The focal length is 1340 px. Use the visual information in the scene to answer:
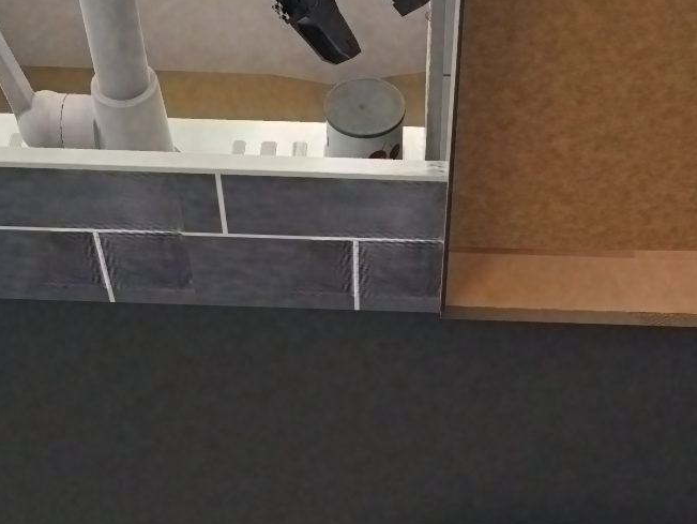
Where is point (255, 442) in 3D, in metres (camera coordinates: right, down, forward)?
(-0.057, 0.111, 0.836)

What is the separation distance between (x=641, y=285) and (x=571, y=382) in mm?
92

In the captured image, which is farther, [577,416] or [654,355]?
[577,416]

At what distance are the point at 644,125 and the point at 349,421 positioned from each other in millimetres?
276

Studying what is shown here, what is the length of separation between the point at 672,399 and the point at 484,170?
0.205 meters

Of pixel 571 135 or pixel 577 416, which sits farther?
pixel 577 416

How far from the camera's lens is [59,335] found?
0.757 m

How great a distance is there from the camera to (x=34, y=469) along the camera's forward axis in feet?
2.876

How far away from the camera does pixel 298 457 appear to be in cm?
84.8

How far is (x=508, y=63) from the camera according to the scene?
2.010 ft

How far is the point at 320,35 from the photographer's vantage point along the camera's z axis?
738mm

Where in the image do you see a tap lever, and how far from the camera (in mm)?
(46, 132), 707 mm

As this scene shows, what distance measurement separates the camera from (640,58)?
606mm

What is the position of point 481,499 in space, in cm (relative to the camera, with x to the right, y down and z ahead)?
(8.8, 15.6, 88.0)

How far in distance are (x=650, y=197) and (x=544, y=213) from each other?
0.055m

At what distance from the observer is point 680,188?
675 mm

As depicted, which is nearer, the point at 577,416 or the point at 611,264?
the point at 611,264

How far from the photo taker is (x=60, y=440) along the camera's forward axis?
0.846 m
